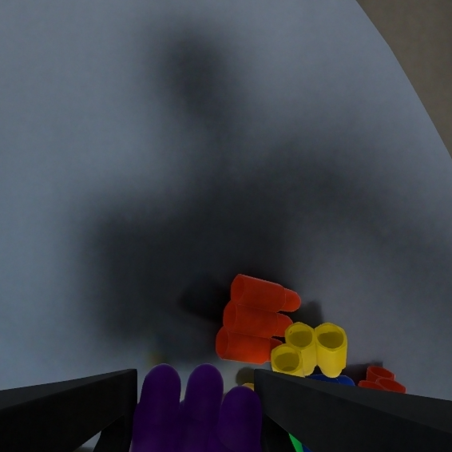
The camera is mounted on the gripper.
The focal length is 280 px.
1. Edge to edge, how wide is the red-orange block seen at (239, 334)? Use a full sentence.
To fit around the red-orange block seen at (239, 334), the fingers should spread 3.3 cm.
2. What depth does the camera see the red-orange block seen at (239, 334) at? Use a full sentence.
The camera sees the red-orange block seen at (239, 334) at a depth of 14.0 cm.
3. Please tell me the depth of the yellow block seen at (314, 350) as seen from the camera. Use a full sentence.
The yellow block seen at (314, 350) appears at a camera distance of 14.0 cm.
